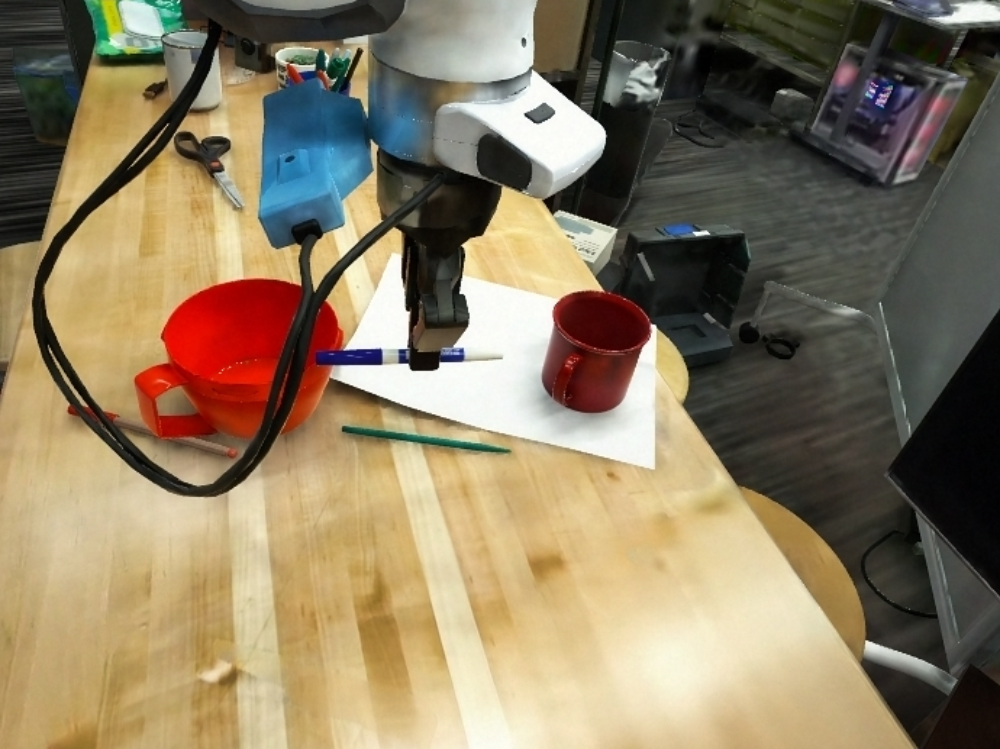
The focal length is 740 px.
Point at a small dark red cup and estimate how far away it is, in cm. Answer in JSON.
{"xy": [583, 354], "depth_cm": 63.6}
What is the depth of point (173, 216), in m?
0.862
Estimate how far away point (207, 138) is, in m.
0.998
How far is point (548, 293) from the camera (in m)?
0.822
